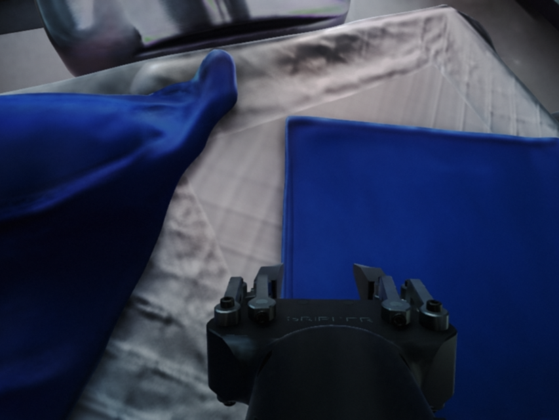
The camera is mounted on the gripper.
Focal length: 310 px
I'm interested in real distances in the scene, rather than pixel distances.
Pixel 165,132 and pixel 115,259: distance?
I'd say 0.119m.
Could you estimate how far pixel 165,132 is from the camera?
That's 0.286m.
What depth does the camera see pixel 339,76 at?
The camera is 0.383m from pixel 339,76.
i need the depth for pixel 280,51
Roughly 0.390m from the viewpoint.
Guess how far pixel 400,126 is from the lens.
That's 0.345m.
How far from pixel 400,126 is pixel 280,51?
Roughly 0.178m in a straight line.
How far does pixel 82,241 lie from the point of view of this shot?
Estimated at 0.234m.
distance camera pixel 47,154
It's roughly 0.236m from the lens.
